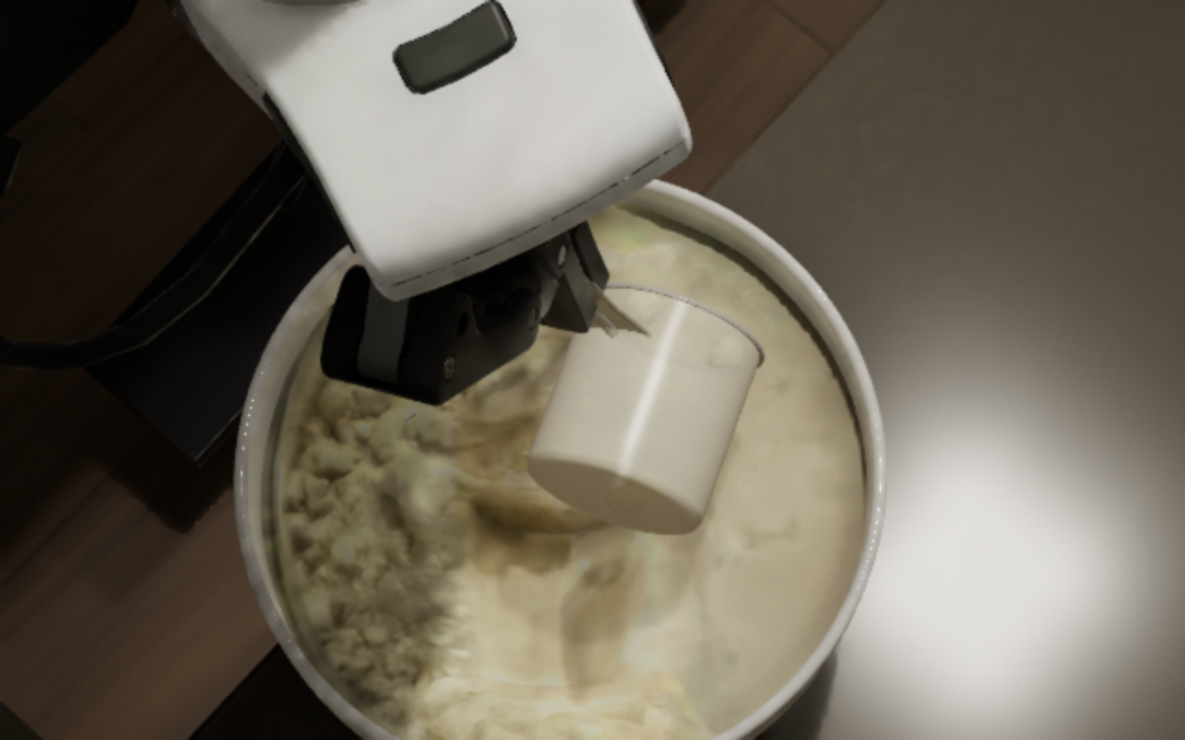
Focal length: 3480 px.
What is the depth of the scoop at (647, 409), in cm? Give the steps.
Physical span ~ 4.5 cm
Endpoints: (555, 380), (732, 437)
Span in the image = sqrt((732 - 555)**2 + (437 - 380)**2) = 186 px
Depth = focal length * physical span / span in the image = 3480 * 4.5 / 186 = 84.2 cm
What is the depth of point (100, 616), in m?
1.90
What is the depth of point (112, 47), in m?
2.01
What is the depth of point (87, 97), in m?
2.00
